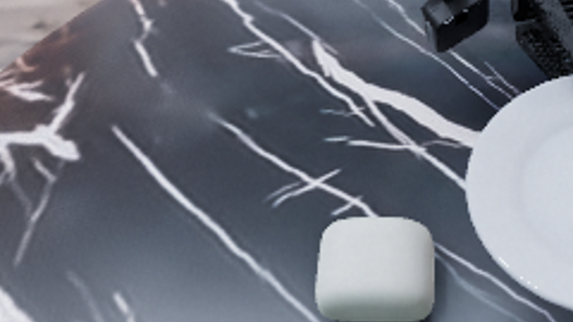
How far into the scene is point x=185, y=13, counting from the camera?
659 mm
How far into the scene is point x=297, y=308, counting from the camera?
465 mm
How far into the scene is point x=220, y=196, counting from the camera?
530 mm
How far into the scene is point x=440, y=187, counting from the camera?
490 mm
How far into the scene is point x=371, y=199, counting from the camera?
498 mm
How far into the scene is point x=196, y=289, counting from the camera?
490 mm
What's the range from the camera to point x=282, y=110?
564 mm
